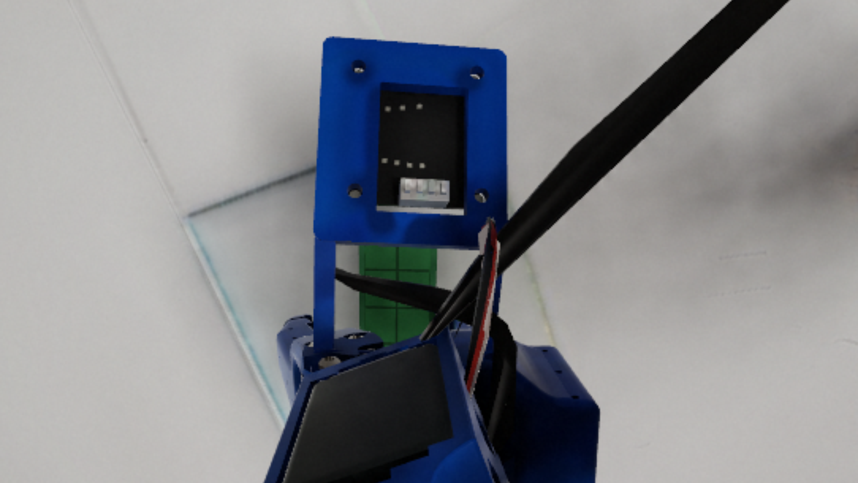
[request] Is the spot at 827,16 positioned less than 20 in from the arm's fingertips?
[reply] Yes
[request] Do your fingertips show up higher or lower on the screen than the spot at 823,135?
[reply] Lower
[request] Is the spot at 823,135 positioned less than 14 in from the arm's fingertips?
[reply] Yes
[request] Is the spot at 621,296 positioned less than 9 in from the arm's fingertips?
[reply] Yes
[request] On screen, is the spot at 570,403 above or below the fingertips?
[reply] Below
